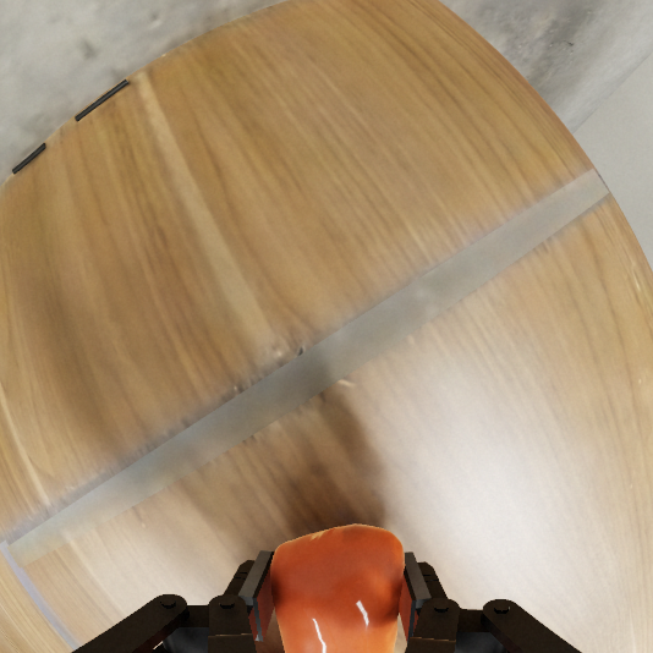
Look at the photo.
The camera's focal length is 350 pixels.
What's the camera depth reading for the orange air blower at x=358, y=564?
0.09 meters
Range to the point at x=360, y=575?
0.09 meters
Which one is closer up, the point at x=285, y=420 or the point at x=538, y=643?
the point at x=538, y=643
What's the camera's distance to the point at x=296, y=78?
0.16 meters
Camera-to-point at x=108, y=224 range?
0.16 meters
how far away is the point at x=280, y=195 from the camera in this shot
0.15 meters
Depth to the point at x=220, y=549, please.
0.14 meters
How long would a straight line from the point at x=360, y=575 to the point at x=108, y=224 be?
0.20 meters
